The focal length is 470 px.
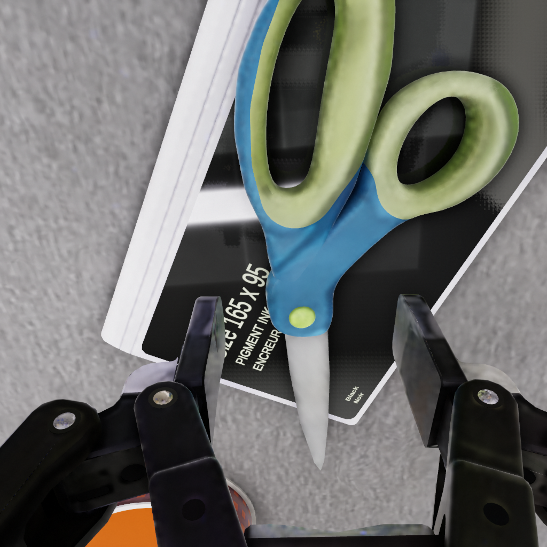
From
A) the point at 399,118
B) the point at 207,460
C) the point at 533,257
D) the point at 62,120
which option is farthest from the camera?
the point at 533,257

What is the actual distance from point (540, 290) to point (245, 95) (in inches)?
5.99

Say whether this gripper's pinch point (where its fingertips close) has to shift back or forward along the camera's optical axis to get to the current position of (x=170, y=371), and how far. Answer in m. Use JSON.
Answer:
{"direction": "back", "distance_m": 0.034}

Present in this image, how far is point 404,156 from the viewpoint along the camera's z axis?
157 millimetres

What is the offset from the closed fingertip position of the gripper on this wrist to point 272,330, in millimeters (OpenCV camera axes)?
(-11, 10, 45)

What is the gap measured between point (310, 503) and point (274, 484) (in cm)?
2.7

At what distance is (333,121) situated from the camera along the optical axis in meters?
0.136

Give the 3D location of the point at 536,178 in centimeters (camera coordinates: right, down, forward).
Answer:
(9.9, -3.6, 17.7)

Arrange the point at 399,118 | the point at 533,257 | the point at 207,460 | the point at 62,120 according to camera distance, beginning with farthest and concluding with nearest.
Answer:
the point at 533,257 > the point at 62,120 > the point at 399,118 > the point at 207,460

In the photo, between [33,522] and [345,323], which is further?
[345,323]

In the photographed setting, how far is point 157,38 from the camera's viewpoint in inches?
6.14

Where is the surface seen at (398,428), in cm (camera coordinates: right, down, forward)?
(6.4, 7.9, 24.0)

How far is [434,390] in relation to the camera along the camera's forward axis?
4.29 inches

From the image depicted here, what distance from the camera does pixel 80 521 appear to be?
0.319ft

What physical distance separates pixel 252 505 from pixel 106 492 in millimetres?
191

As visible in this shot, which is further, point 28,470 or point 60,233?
point 60,233

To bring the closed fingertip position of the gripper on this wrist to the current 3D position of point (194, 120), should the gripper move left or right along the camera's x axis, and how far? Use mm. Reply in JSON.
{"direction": "left", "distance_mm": 37}

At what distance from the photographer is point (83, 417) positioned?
3.62 inches

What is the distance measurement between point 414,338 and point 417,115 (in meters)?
0.065

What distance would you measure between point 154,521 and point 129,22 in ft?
0.485

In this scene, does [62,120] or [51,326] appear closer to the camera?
[62,120]

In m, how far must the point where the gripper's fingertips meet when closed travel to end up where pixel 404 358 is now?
0.031

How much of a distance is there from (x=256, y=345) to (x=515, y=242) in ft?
0.372

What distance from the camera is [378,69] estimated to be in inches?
5.09

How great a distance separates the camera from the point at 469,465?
7.7 cm

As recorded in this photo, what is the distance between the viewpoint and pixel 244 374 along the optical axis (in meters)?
0.201

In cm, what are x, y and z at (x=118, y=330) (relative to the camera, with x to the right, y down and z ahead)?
(-6.3, 2.3, 19.2)
